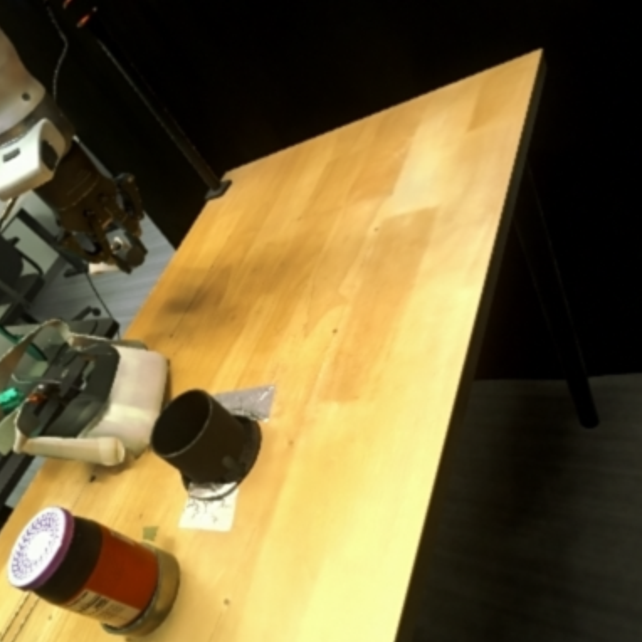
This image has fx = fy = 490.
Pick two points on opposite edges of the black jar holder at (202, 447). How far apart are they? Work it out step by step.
Actual size ≈ 16.3 cm
Edges: (180, 527), (218, 393)
Apparent size = sqrt((218 - 180)^2 + (527 - 393)^2) = 139 px
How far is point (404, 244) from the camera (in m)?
0.562
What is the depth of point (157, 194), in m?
1.189
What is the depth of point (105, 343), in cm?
71.4
